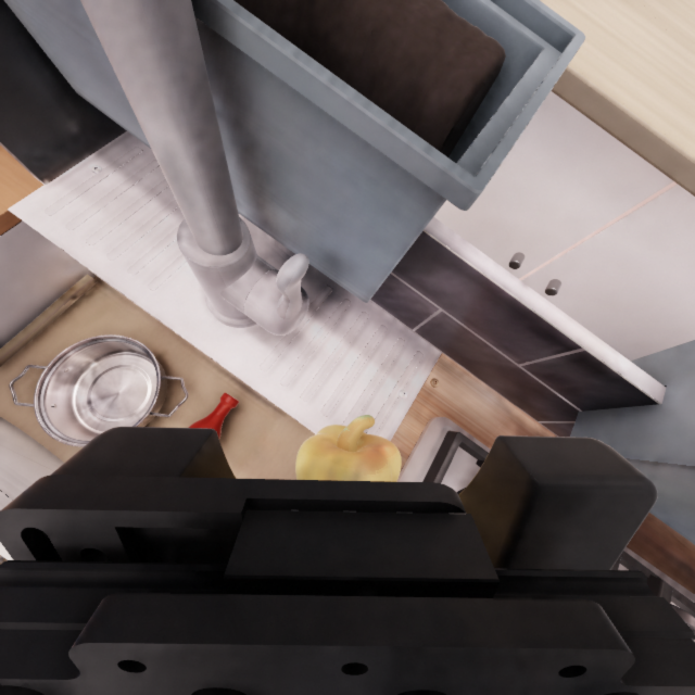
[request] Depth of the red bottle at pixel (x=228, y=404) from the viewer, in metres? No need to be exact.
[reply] 0.26 metres
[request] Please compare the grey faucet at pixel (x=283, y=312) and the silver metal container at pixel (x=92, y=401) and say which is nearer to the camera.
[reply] the grey faucet
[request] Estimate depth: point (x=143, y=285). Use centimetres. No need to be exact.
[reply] 21 centimetres
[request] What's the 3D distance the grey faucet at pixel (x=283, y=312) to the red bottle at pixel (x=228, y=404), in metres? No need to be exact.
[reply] 0.15 metres
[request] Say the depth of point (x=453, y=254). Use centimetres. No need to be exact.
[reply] 15 centimetres
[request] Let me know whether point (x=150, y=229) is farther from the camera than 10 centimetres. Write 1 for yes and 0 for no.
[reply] 1
